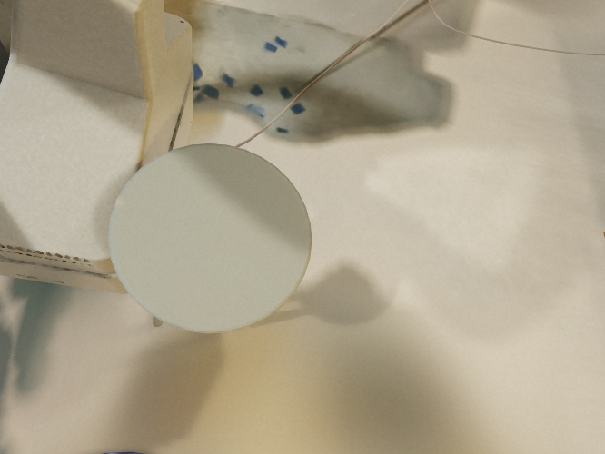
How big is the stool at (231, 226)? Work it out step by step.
Real size ≈ 26.5 cm
Edge pixels: (121, 282), (299, 193)
Size in the image = √((299 - 121)² + (282 - 193)²) = 199 px
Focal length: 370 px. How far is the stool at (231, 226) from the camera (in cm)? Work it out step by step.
Distance from the camera = focal length · real size / size in the image = 370 · 26.5 / 199 = 49.3 cm
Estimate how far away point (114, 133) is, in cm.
50.1
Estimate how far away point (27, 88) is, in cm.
47.0
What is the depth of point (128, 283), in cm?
45.3
